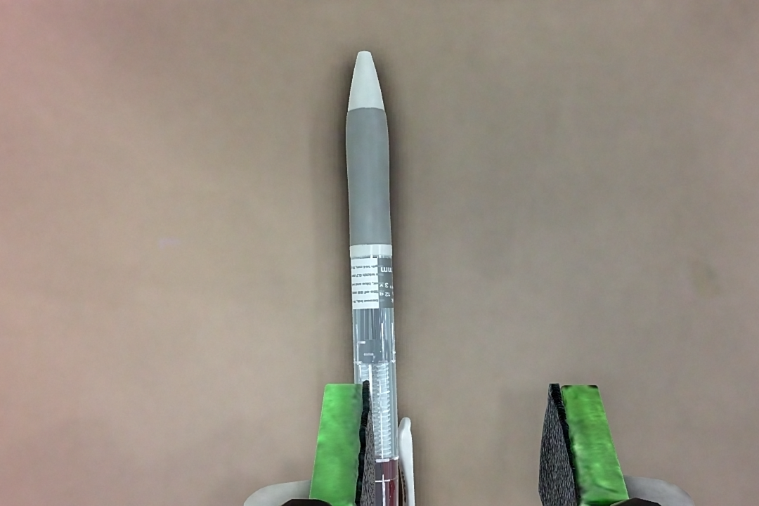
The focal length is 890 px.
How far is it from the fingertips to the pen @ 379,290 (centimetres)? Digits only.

5.4

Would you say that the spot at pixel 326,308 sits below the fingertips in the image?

no

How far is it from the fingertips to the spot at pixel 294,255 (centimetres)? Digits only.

7.7

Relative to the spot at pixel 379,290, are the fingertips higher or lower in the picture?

lower

